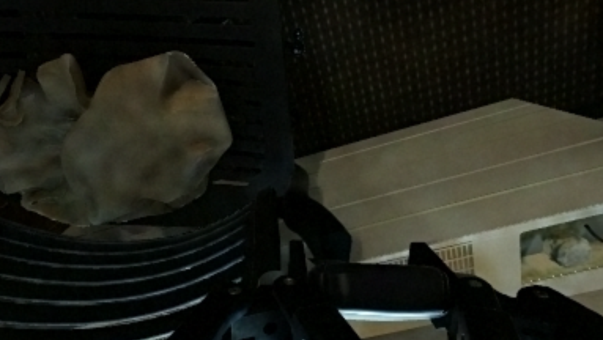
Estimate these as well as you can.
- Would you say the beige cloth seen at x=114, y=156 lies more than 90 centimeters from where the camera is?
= No
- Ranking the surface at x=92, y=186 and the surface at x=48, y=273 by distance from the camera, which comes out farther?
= surface at x=92, y=186
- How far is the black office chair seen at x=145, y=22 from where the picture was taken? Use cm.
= 45.8
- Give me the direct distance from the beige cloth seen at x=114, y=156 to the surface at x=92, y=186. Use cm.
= 5.0
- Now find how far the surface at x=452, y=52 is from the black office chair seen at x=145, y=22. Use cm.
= 72.8
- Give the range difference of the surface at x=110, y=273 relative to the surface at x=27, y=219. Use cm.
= -34.4
